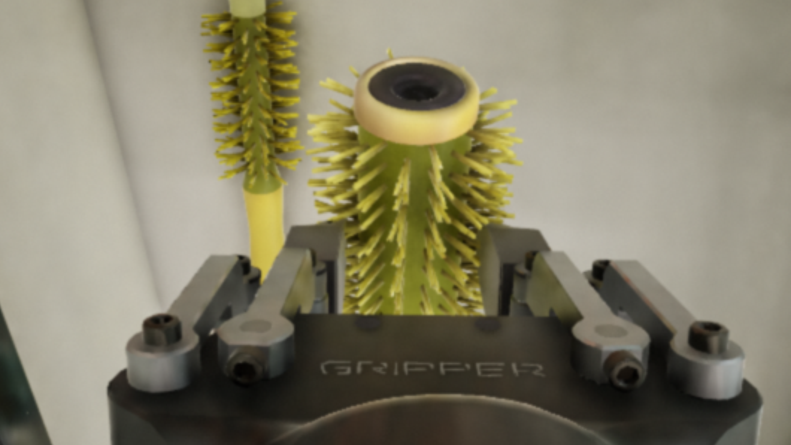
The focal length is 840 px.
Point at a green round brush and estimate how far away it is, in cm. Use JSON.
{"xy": [424, 138], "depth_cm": 19.1}
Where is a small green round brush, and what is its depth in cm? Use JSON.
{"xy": [245, 18], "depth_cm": 32.3}
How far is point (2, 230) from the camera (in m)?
0.336
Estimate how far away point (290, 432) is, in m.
0.102
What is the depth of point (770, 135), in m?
0.309
